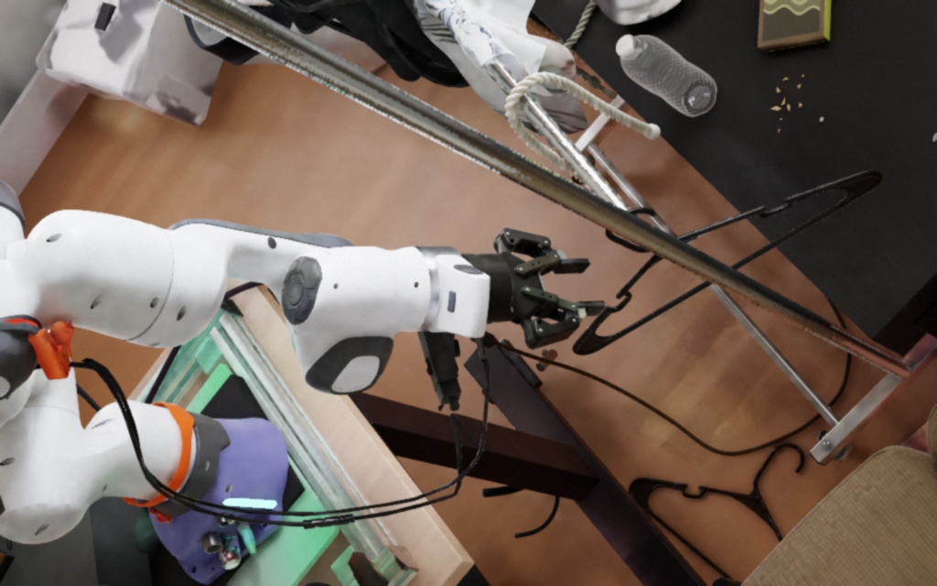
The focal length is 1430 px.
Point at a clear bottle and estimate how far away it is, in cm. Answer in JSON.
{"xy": [661, 80], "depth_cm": 182.5}
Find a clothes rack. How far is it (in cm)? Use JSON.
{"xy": [605, 215], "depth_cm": 138.5}
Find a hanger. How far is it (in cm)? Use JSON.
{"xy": [640, 488], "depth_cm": 237.3}
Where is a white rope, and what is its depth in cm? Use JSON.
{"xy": [607, 108], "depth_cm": 165.4}
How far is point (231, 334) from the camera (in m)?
1.94
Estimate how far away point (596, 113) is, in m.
2.62
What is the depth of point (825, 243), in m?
1.78
